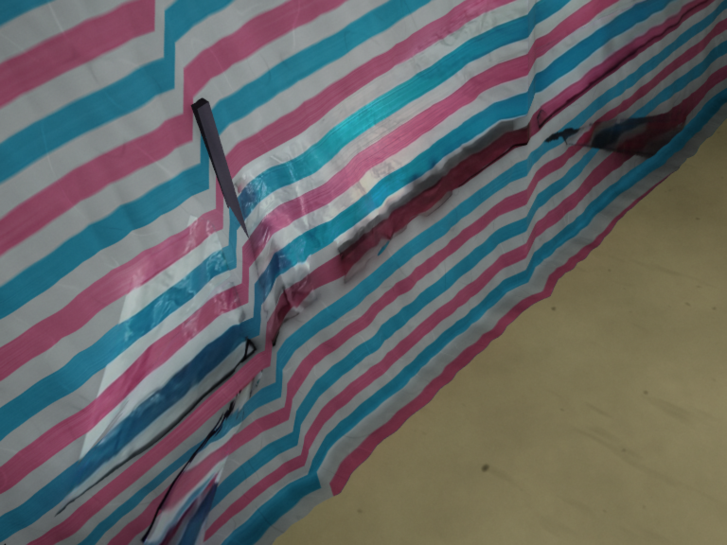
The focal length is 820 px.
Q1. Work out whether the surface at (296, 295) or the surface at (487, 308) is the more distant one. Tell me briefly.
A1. Probably the surface at (487, 308).

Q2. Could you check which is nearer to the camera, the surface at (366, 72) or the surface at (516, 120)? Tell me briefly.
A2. The surface at (366, 72), by the look of it.

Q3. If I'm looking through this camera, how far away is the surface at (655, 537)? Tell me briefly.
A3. Approximately 8.1 feet.

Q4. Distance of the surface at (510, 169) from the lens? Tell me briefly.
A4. It's roughly 9.3 feet from the lens.

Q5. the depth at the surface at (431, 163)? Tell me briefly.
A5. About 8.3 feet from the camera.

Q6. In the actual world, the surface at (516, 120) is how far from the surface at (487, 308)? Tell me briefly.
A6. Around 2.7 feet, point to point.

